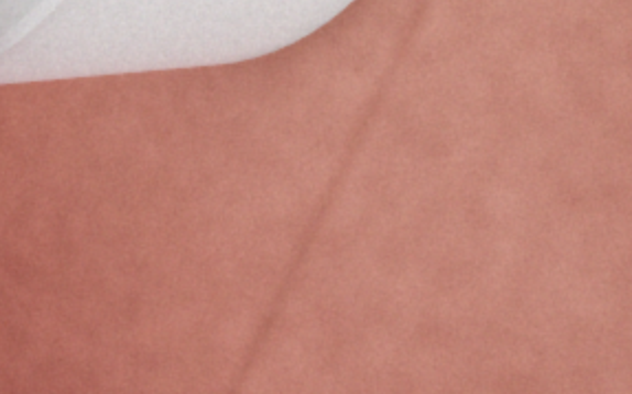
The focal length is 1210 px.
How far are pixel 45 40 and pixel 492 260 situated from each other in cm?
18.3

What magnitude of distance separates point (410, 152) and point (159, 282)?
0.107m

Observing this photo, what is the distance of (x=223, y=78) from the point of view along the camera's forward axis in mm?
425

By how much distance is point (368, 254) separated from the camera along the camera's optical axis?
409mm

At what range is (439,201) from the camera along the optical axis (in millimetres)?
398

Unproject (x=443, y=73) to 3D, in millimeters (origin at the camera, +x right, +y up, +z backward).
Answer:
(42, 40, -395)

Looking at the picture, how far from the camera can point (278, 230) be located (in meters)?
0.421

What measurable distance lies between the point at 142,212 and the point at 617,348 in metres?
0.174

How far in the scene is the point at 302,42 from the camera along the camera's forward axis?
1.355 ft

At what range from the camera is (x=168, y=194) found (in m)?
0.437

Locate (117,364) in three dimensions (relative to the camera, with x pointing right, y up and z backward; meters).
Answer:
(-0.073, -0.062, -0.450)

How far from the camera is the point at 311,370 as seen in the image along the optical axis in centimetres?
42.0

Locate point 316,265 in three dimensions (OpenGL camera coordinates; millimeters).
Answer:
(0, -23, -417)

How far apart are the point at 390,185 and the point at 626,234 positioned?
0.078m

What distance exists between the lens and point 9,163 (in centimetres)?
46.2

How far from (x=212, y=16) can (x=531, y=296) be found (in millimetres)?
143

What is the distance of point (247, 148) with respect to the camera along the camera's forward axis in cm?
42.4
